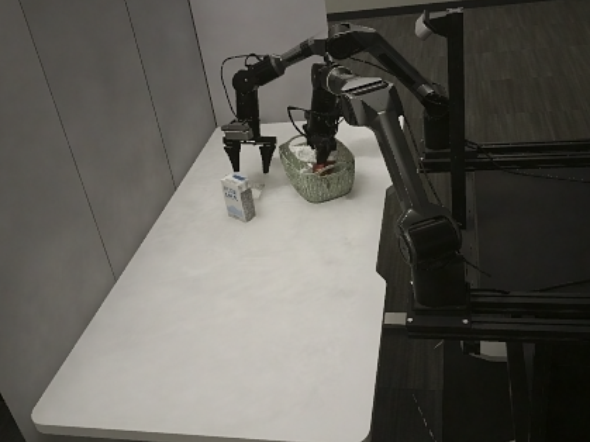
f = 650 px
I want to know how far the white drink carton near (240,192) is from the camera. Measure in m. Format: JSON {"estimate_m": 1.54}
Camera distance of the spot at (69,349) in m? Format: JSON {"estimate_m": 1.27}
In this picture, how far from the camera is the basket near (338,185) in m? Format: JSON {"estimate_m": 1.59}
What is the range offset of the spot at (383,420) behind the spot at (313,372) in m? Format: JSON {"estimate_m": 0.82}
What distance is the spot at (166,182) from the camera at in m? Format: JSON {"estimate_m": 1.72}
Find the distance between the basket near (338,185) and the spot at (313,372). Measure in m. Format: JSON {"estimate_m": 0.57}
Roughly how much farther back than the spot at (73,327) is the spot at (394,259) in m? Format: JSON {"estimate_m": 1.32}
